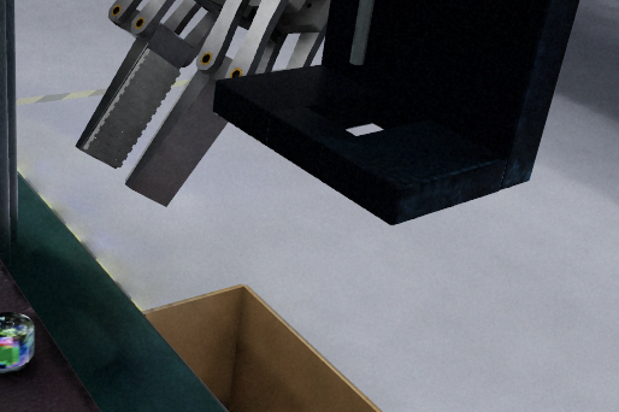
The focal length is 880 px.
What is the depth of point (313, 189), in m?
2.235
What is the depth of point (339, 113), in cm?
20.0
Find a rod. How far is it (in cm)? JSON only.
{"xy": [358, 47], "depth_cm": 18.3}
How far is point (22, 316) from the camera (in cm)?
32.1
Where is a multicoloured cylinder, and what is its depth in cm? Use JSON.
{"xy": [10, 339], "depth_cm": 30.9}
